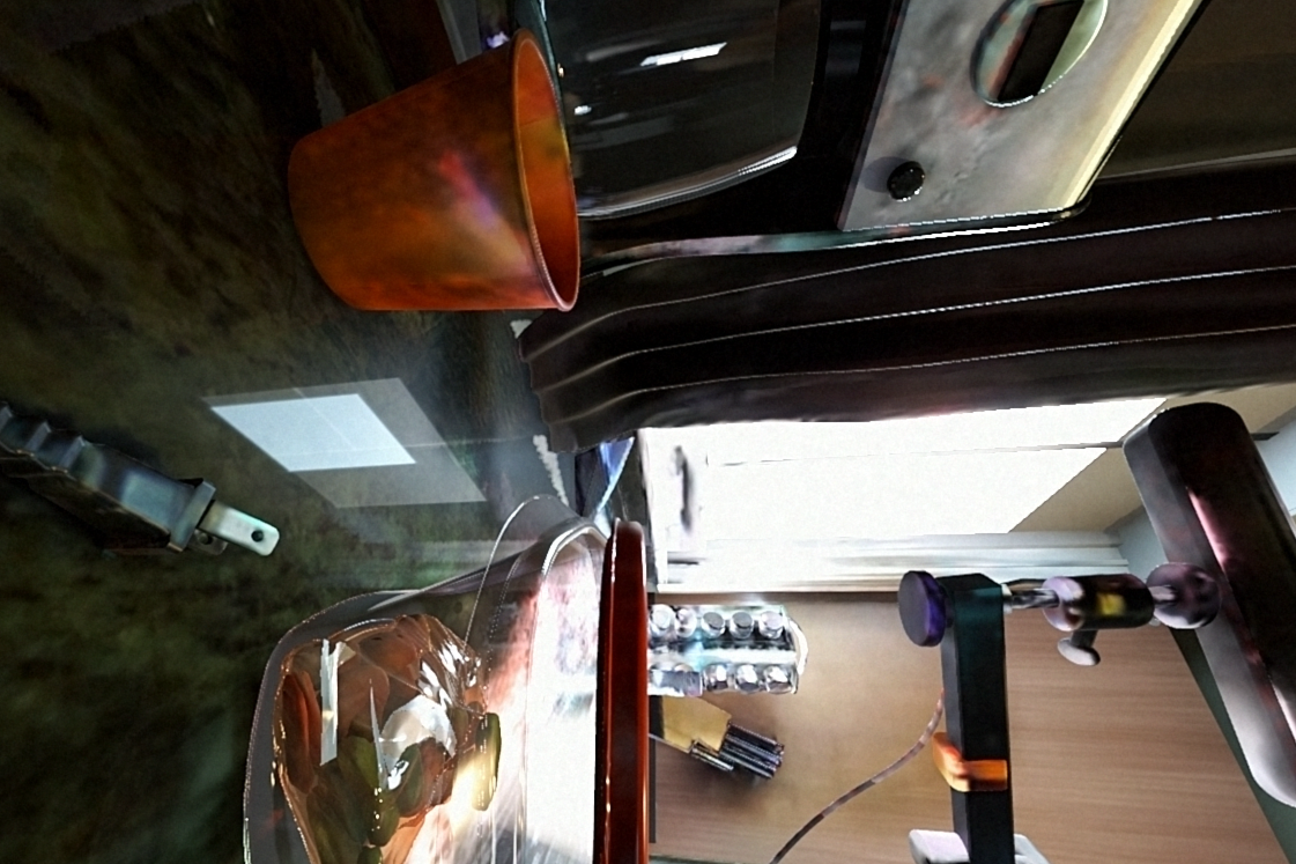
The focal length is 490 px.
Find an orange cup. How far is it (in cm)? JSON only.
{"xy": [442, 209], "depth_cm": 14.6}
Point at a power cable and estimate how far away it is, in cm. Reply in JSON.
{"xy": [115, 500], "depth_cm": 9.3}
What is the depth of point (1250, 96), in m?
0.405
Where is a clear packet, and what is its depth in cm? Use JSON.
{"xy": [308, 814], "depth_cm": 12.7}
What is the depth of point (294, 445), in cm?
16.0
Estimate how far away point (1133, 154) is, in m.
0.446
